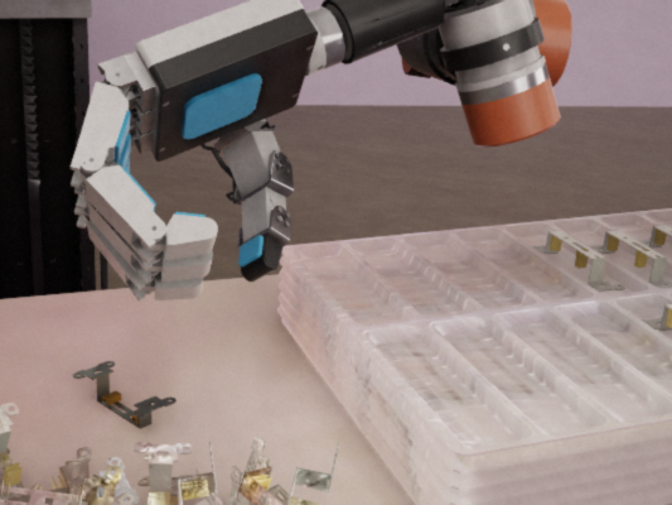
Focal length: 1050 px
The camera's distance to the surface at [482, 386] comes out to 26.2 inches.
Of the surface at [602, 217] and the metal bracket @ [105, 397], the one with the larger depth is the surface at [602, 217].
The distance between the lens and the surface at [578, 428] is 25.2 inches.
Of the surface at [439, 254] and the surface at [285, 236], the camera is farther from the surface at [439, 254].
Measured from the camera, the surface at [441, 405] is 25.8 inches away.
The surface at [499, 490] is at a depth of 23.9 inches.
